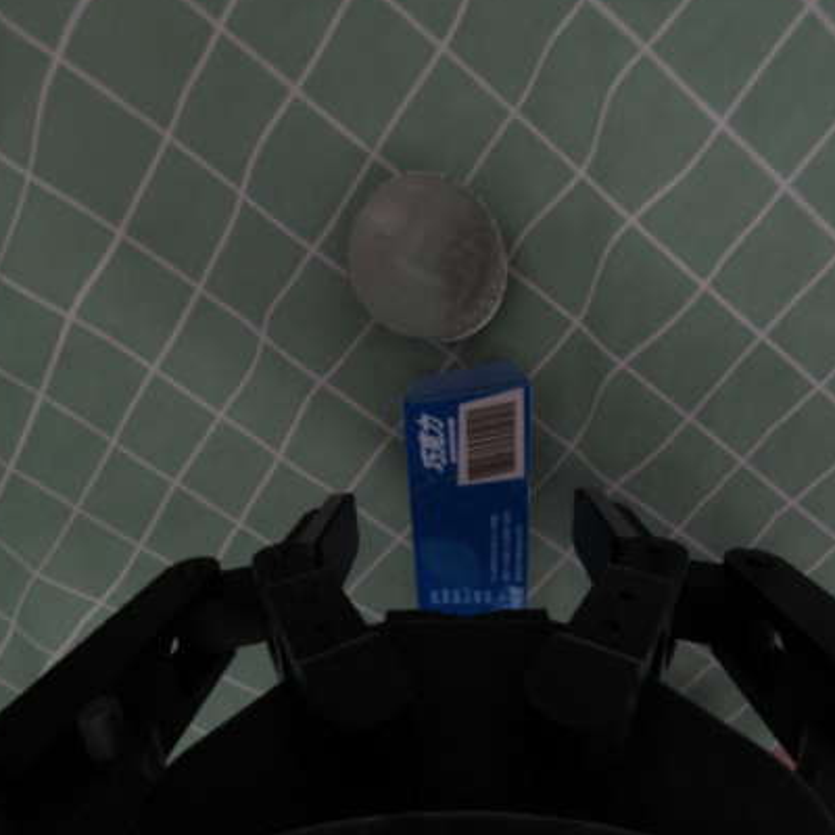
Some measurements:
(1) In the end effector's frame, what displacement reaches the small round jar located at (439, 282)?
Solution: Left 1.0 centimeters, up 7.7 centimeters, forward 5.2 centimeters
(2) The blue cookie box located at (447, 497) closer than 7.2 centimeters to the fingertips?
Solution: Yes
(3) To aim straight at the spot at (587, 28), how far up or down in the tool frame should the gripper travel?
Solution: Up 17.7 centimeters
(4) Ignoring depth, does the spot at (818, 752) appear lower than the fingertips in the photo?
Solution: Yes
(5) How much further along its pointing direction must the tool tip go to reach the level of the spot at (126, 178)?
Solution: Roughly 8.9 centimeters
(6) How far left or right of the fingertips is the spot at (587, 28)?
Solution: Right 4.9 centimeters
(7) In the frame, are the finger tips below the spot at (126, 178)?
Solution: Yes
